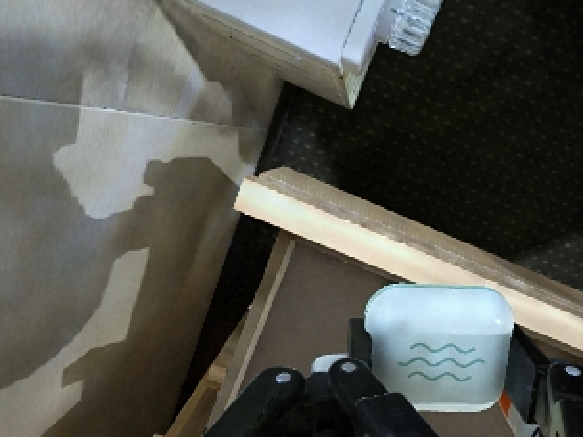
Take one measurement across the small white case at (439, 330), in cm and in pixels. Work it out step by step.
Real span ≈ 4.7 cm
Endpoints: (439, 284), (439, 411)
Span in the image = 411 - 284 = 127 px
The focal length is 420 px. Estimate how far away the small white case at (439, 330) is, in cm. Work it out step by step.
Depth = focal length · real span / span in the image = 420 · 4.7 / 127 = 15.5 cm
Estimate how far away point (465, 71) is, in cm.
81.2
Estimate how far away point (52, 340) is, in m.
0.31
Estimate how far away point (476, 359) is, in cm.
14.5
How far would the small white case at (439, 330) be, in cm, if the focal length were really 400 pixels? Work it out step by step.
Depth = focal length · real span / span in the image = 400 · 4.7 / 127 = 14.8 cm
